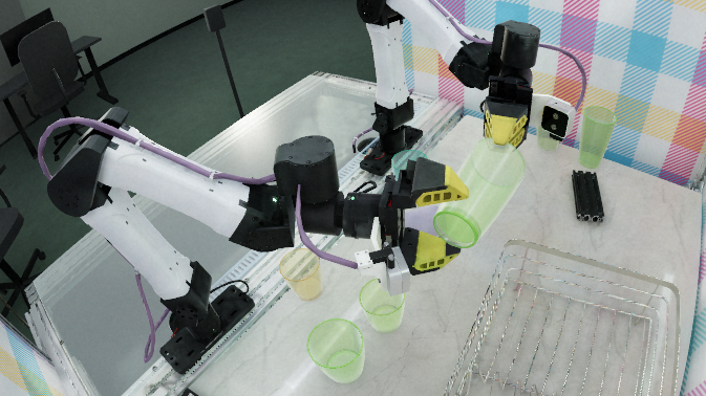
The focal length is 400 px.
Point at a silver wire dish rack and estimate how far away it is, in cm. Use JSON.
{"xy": [666, 283], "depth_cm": 52.3}
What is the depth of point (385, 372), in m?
0.59
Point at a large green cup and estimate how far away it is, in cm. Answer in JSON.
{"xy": [461, 219], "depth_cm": 44.8}
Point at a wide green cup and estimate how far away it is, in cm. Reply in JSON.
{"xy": [327, 351], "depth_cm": 60.5}
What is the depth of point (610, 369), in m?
0.54
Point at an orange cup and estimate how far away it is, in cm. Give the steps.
Pixel: (294, 271)
Edge pixels: (290, 251), (319, 296)
Size in pixels = √((319 − 290)² + (296 − 251)²) = 54 px
Actual size ≈ 9.9 cm
Distance from the camera = focal length × actual size / size in pixels = 400 × 9.9 / 54 = 73.3 cm
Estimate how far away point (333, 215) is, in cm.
47.5
